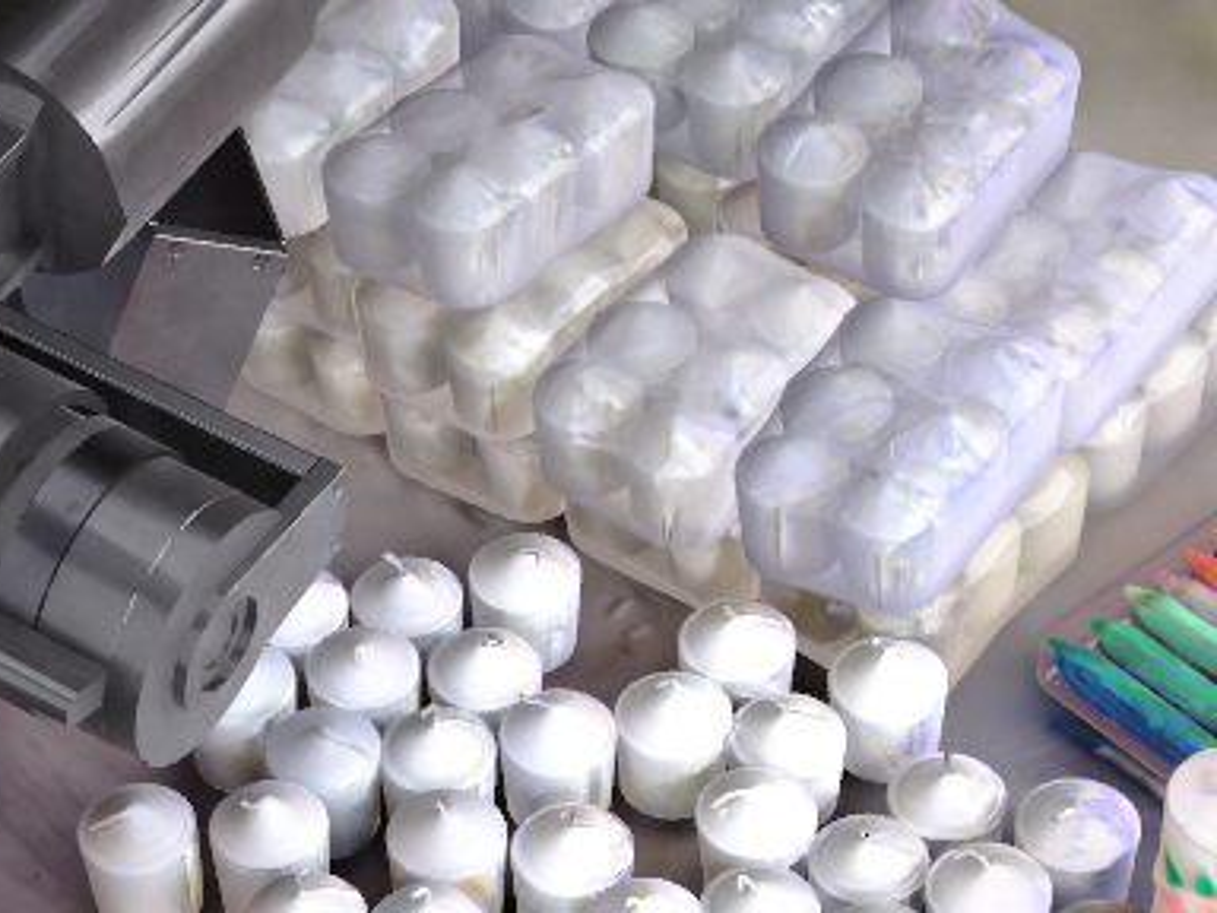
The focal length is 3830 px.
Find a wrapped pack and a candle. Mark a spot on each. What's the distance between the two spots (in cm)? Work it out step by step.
Wrapped pack: at (930, 198), depth ≈ 127.7 cm
Candle: at (153, 863), depth ≈ 120.9 cm
Difference across the image ≈ 33.3 cm
Depth difference = 127.7 - 120.9 = 6.8 cm
Distance = √(difference across the image² + depth difference²) = √(33.3² + 6.8²) = 34.0 cm
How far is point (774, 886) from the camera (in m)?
1.19
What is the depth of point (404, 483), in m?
1.39
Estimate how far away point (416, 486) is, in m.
1.39
